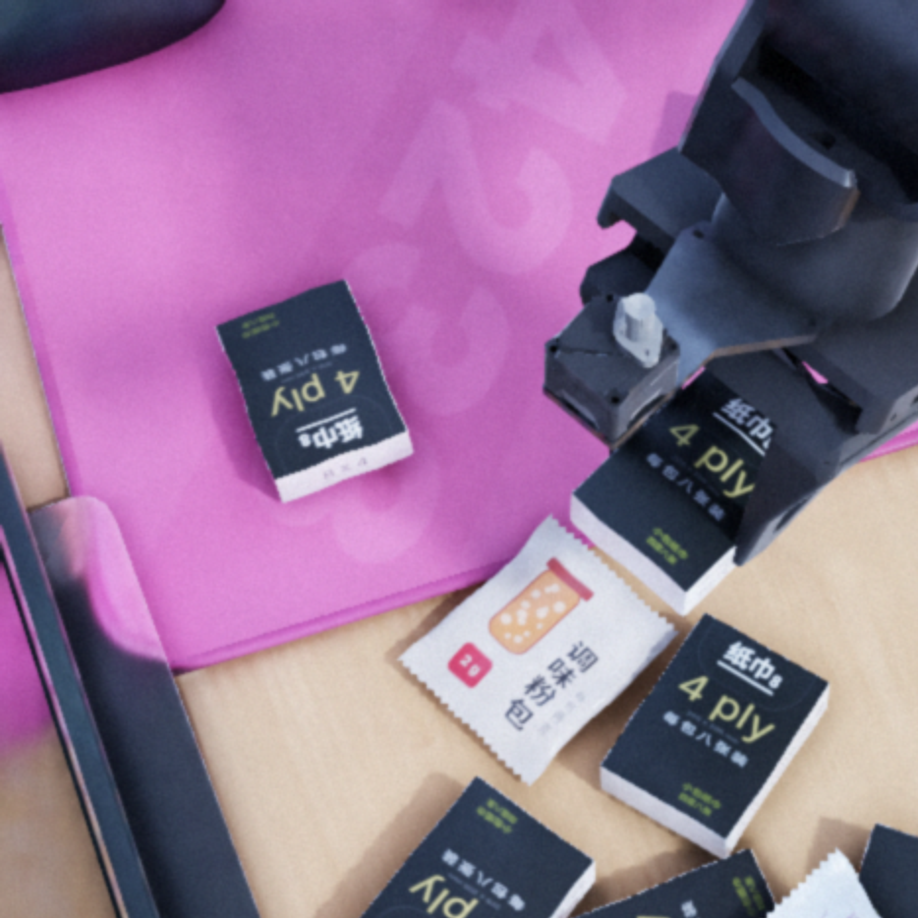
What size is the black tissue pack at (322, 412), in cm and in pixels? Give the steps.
Actual span ≈ 6.5 cm
Endpoints: (280, 302), (348, 477)
Span in pixels = √((348 - 280)² + (477 - 302)²) = 188 px
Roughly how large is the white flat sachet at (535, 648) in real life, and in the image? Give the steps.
Actual span ≈ 7.0 cm
Endpoints: (463, 723), (611, 572)
Span in pixels = √((611 - 463)² + (723 - 572)²) = 211 px
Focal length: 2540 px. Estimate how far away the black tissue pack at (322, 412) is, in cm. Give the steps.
Distance = focal length × actual span / span in pixels = 2540 × 6.5 / 188 = 87.8 cm
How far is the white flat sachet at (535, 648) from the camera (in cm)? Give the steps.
Distance = focal length × actual span / span in pixels = 2540 × 7.0 / 211 = 84.3 cm
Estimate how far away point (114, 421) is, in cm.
86.9
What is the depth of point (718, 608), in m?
0.841
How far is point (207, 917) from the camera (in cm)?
78.6
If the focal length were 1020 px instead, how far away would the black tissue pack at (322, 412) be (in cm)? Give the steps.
Distance = focal length × actual span / span in pixels = 1020 × 6.5 / 188 = 35.3 cm
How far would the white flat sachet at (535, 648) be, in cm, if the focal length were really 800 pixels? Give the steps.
Distance = focal length × actual span / span in pixels = 800 × 7.0 / 211 = 26.5 cm
